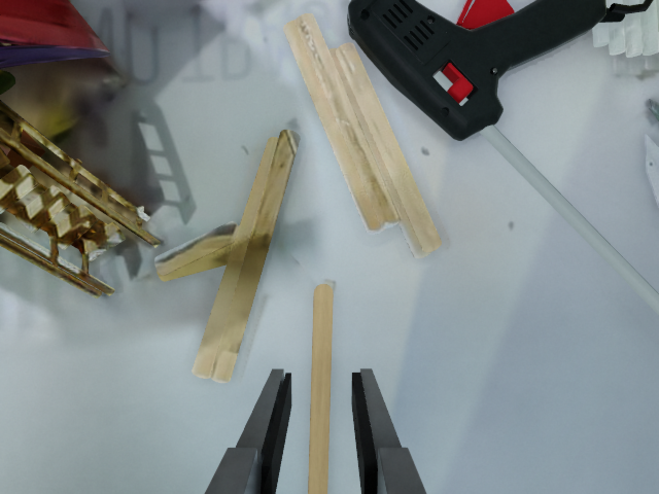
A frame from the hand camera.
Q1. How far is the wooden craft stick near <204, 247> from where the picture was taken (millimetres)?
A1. 195 millimetres

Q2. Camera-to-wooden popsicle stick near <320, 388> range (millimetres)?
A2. 196 millimetres

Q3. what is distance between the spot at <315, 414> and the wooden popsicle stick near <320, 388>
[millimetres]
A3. 14 millimetres

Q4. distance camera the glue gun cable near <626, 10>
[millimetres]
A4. 177 millimetres

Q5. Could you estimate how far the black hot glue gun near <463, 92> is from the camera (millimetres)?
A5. 178 millimetres

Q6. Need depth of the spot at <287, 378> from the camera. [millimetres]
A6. 119 millimetres

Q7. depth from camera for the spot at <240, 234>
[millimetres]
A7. 193 millimetres

